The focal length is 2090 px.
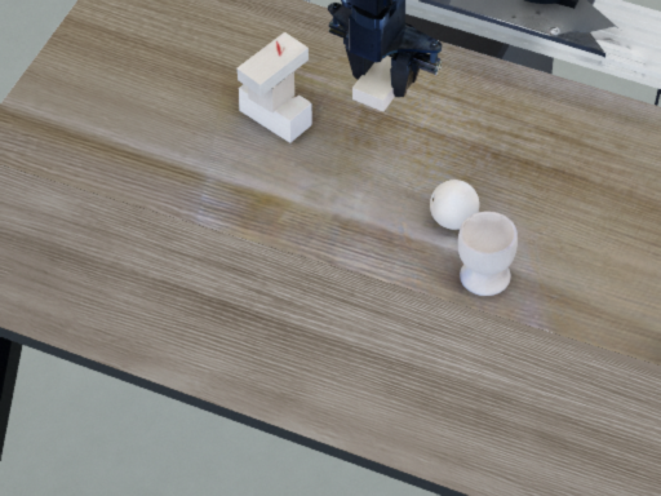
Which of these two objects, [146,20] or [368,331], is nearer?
[368,331]

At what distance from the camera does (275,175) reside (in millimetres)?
1834

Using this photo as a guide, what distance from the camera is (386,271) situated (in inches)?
69.40

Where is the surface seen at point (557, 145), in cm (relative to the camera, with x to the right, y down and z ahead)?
(20.1, -9.1, 185.4)

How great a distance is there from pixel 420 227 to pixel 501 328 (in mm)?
257

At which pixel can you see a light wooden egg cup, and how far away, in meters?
(486,253), 1.699 meters

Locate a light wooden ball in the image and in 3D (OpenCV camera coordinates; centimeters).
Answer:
(447,195), at (9.8, -4.4, 176.4)

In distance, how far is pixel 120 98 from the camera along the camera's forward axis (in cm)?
189.5

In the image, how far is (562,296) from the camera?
1.74 metres

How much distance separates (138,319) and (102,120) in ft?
1.19

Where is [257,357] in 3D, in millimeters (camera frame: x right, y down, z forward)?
(-54, 80, 1538)

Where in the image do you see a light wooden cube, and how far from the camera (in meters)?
[285,88], 1.833 meters

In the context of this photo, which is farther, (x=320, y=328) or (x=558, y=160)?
(x=558, y=160)

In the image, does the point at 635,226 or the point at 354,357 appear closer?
the point at 354,357

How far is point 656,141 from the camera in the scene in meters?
1.85

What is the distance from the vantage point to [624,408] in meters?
1.51

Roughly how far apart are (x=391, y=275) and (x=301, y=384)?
260 millimetres

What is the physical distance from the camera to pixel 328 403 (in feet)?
4.96

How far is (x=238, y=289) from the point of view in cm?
157.9

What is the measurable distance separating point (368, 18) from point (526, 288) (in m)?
0.28

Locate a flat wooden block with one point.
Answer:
[279, 52]
